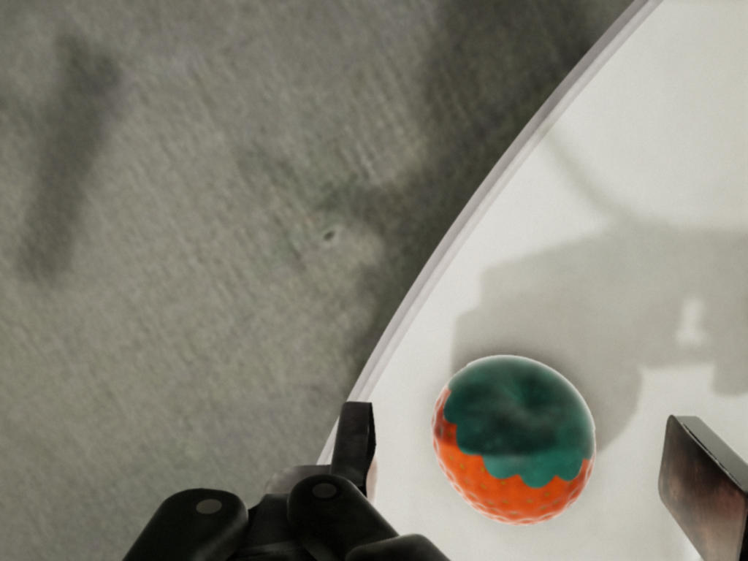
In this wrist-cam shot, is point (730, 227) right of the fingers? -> yes
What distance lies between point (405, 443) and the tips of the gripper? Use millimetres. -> 47 mm
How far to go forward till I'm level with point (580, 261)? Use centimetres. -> 3.4 cm
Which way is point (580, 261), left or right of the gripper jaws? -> right
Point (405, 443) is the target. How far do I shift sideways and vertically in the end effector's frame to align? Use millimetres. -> left: 25 mm and down: 22 mm
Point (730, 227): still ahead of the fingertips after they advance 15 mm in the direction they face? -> yes
